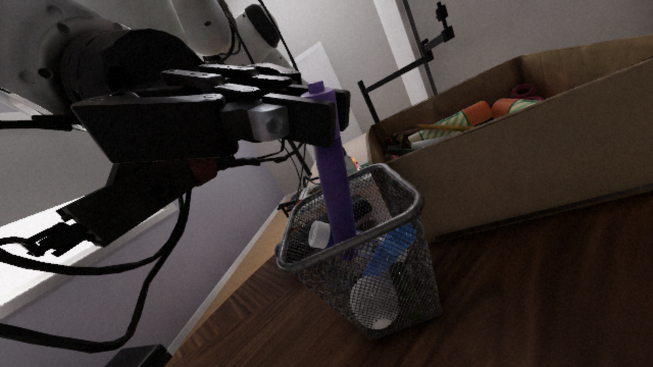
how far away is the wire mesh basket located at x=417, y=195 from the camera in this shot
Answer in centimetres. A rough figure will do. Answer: 12cm.
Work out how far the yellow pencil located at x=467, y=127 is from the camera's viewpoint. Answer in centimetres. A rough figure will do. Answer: 26cm.
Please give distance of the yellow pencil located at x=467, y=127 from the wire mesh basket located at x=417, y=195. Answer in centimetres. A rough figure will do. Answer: 20cm.
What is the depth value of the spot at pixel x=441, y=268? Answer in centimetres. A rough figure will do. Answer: 20cm.
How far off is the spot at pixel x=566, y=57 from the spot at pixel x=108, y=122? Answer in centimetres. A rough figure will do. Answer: 40cm.
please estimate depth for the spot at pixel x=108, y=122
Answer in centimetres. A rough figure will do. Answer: 9cm.
